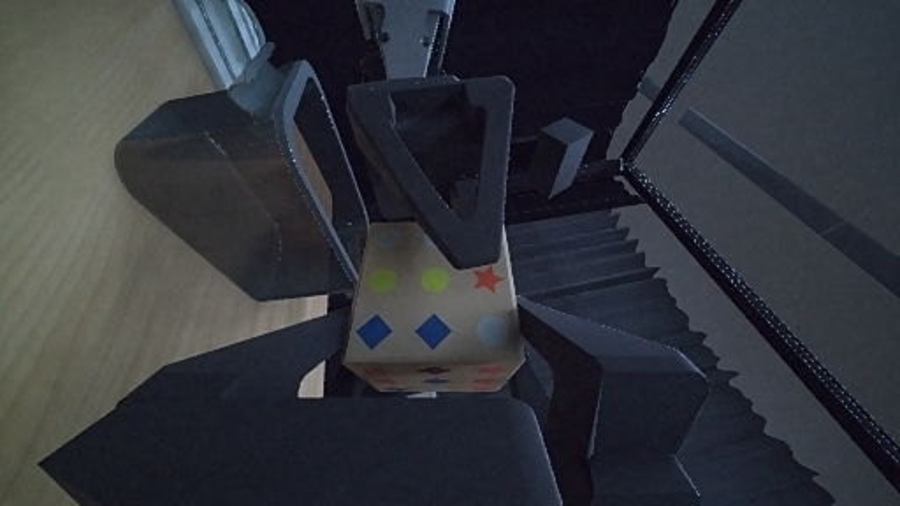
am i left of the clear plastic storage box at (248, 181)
no
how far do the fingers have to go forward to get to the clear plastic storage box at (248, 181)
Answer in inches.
Looks like 3.9 inches.
